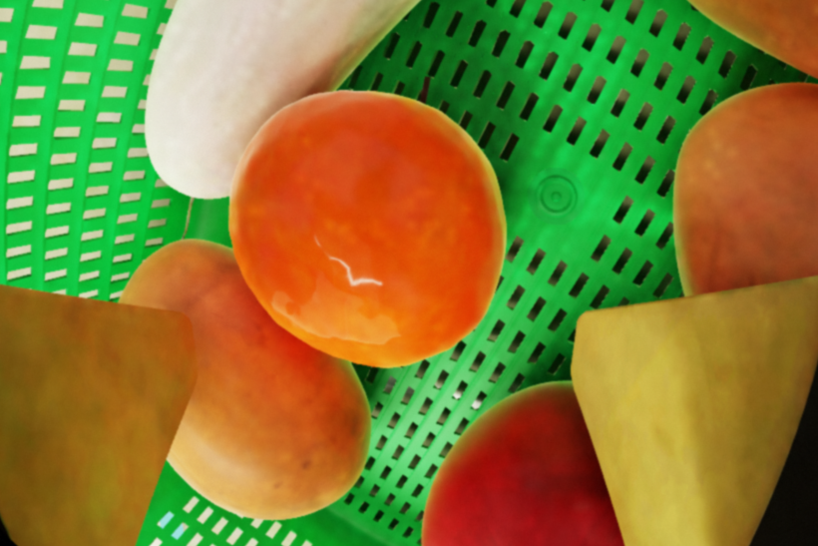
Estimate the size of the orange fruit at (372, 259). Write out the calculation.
Physical size ≈ 5.3 cm
Edge pixels: (346, 89), (390, 367)
Size in pixels = √((390 - 346)² + (367 - 89)²) = 281 px
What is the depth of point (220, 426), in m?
0.110
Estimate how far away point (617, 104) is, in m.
0.113
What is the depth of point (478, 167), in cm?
8.6
